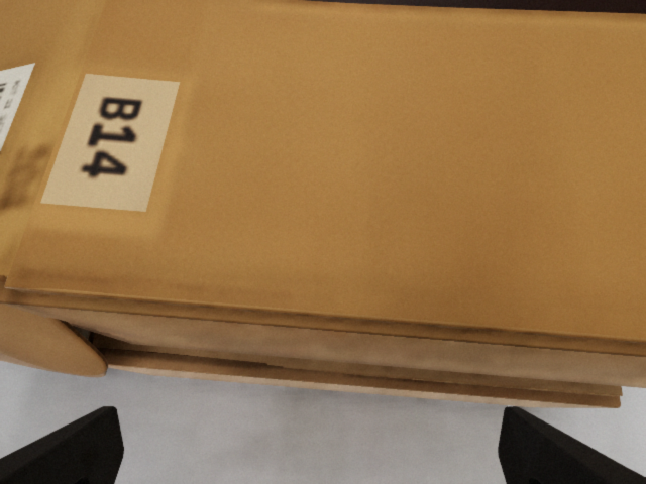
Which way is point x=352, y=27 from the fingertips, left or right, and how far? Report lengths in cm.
1.2 cm to the right

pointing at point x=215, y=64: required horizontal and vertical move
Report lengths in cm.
2.8 cm to the left and 8.2 cm up

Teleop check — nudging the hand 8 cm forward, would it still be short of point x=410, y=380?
nope

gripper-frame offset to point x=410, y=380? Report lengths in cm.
3.6 cm to the right, 2.8 cm down and 5.5 cm forward

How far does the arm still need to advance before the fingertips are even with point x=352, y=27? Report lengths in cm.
6.1 cm

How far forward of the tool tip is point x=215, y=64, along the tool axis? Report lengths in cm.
5.1 cm

